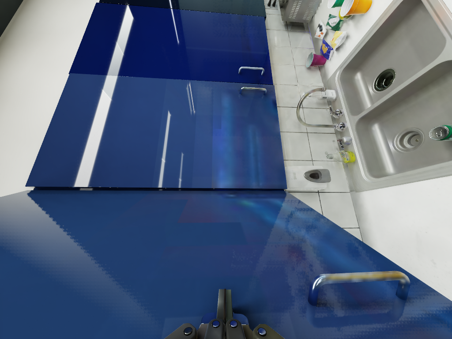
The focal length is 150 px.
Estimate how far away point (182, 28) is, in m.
0.734
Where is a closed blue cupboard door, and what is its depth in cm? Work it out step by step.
Pixel: (115, 114)
Opposite edges: (47, 130), (280, 132)
Size in pixels = sqrt((280 - 47)^2 + (132 - 130)^2) = 233 px
Real size ≈ 83.0 cm
Distance = focal length * real size / size in pixels = 150 * 83.0 / 233 = 53.4 cm
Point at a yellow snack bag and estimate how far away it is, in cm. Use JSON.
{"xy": [335, 40], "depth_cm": 100.0}
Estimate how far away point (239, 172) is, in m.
0.538
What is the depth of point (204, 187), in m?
0.513
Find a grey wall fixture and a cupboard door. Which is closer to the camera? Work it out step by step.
Grey wall fixture: pixel (322, 175), depth ≈ 83.4 cm
Cupboard door: pixel (233, 43), depth ≈ 73.0 cm
Compare the depths: 73.0 < 83.4
Closer: cupboard door
